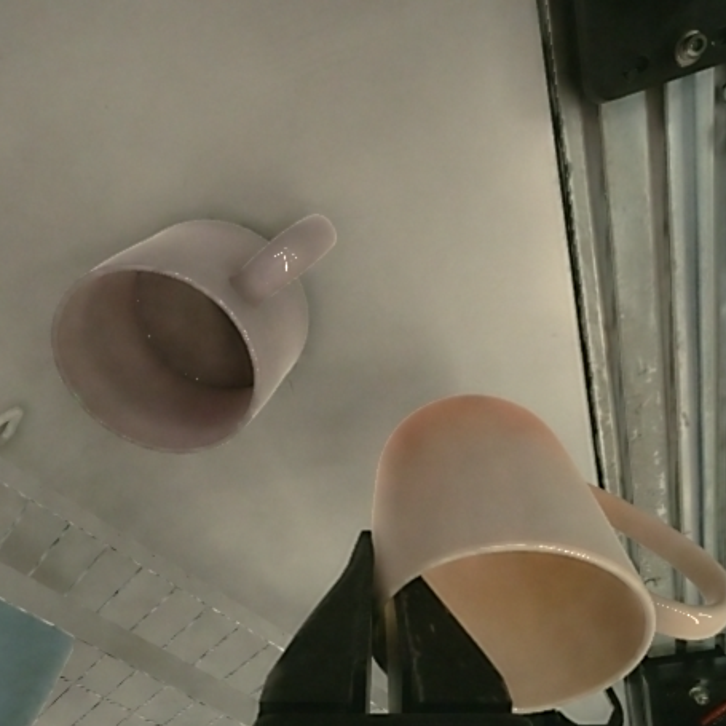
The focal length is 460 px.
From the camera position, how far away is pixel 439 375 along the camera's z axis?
288 mm

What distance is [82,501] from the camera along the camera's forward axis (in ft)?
1.14

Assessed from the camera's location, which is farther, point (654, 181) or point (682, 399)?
point (682, 399)

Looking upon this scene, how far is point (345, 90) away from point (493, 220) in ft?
0.33

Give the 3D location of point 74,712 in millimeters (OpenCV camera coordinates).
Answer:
(-291, 353, 460)

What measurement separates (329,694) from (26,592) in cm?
21.6

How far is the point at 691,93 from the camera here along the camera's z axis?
219mm

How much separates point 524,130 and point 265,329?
0.532ft

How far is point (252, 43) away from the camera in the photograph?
0.741ft

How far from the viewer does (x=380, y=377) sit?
0.955 feet

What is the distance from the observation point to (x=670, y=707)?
0.37 metres

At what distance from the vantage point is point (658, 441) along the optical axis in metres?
0.29

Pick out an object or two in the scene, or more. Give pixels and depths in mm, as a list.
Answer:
- pink cup (562,629): 172 mm
- white dish rack (152,659): 250 mm
- purple cup (177,323): 276 mm

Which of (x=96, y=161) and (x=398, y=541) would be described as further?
(x=96, y=161)

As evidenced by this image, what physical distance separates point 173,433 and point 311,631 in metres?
0.14

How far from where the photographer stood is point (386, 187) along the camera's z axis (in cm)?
24.7

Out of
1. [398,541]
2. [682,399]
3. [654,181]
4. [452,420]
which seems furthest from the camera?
[682,399]

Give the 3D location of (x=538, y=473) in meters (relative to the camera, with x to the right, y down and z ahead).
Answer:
(0.058, 0.036, 0.149)
